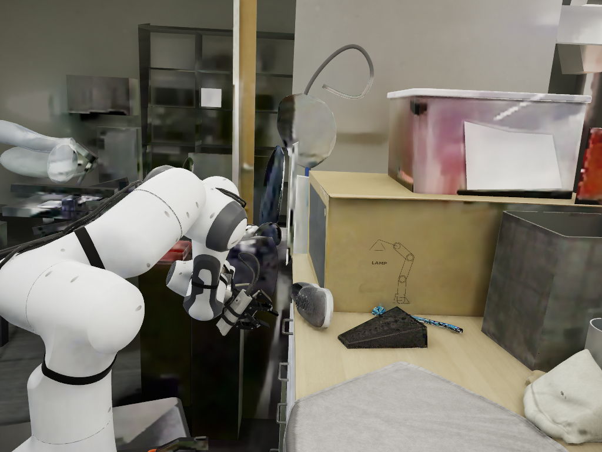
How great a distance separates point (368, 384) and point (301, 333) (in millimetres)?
262

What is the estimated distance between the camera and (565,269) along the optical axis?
1040 millimetres

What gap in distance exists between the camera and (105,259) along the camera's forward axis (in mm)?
741

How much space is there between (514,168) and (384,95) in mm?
1755

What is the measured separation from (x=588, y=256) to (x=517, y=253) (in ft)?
0.520

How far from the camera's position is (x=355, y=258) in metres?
1.314

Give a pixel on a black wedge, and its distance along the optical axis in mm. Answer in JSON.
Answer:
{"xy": [384, 329], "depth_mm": 1196}

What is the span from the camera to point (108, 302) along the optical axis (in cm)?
61.3

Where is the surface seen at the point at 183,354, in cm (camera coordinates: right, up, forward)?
(-56.4, -61.4, 235.5)

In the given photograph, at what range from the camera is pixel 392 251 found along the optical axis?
1308 mm

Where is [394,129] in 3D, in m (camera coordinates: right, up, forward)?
(0.302, 0.311, 1.585)

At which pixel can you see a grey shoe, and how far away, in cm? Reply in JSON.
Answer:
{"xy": [311, 298], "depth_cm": 124.9}

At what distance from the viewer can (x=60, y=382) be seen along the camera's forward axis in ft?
2.153

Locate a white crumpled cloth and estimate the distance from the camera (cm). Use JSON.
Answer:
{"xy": [574, 396], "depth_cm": 90.0}

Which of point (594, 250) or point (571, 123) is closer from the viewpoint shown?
point (594, 250)

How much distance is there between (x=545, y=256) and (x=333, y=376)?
20.91 inches

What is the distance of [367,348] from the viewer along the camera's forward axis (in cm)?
115.9

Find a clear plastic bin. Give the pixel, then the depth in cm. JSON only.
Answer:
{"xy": [506, 135], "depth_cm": 130.4}

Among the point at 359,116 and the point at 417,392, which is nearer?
the point at 417,392

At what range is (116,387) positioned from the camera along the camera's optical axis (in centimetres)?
255.1

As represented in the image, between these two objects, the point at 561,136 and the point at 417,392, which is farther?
the point at 561,136
